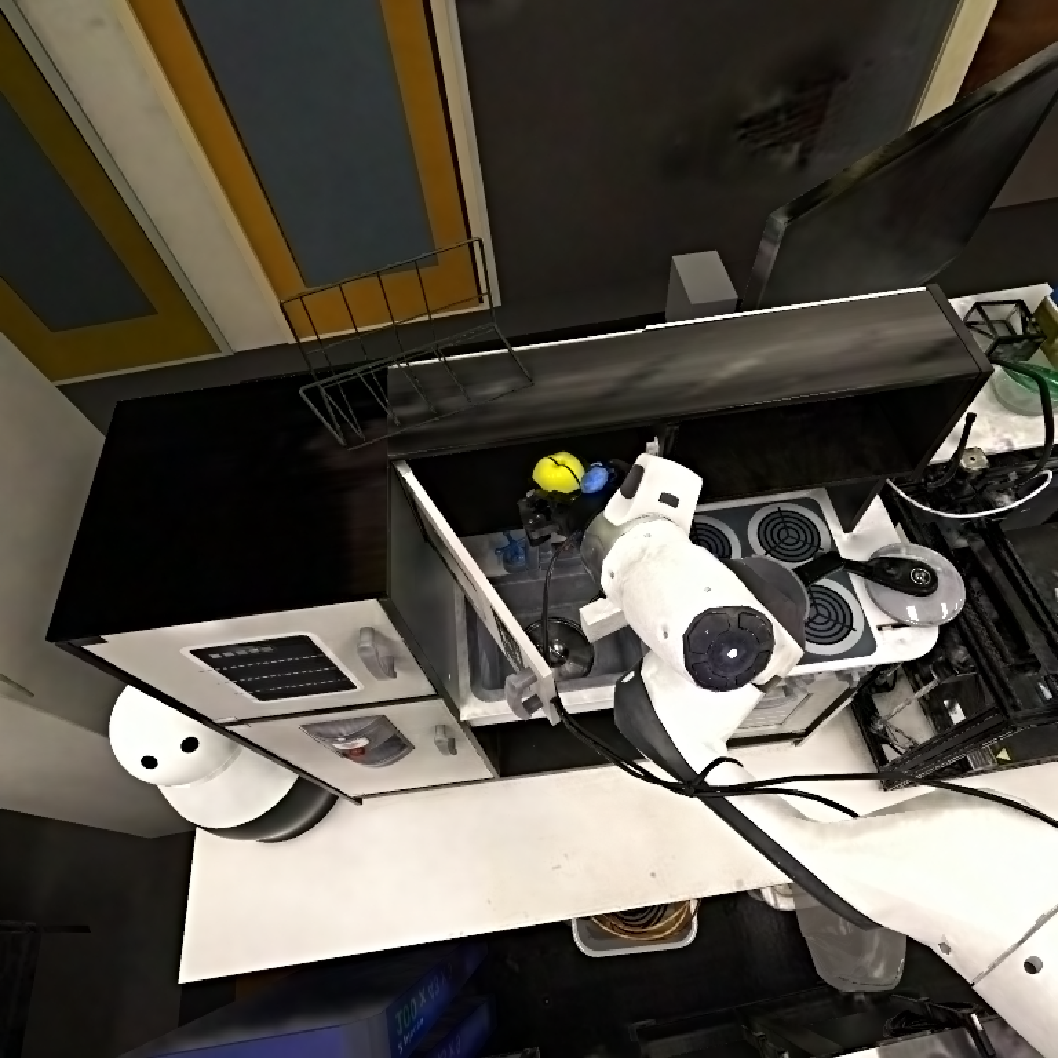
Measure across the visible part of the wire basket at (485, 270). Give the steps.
Actual size ≈ 12.3 cm
Edges: (374, 270), (419, 395)
Size in pixels = sqrt((419 - 374)^2 + (395 - 270)^2) = 133 px
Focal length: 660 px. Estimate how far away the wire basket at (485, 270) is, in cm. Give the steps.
Depth = focal length * actual size / size in pixels = 660 * 12.3 / 133 = 61.0 cm
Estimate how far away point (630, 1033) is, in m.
1.751
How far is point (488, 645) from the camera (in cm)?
96.9
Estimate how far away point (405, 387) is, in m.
0.699
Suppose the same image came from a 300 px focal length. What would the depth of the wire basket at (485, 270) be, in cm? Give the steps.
Depth = focal length * actual size / size in pixels = 300 * 12.3 / 133 = 27.7 cm
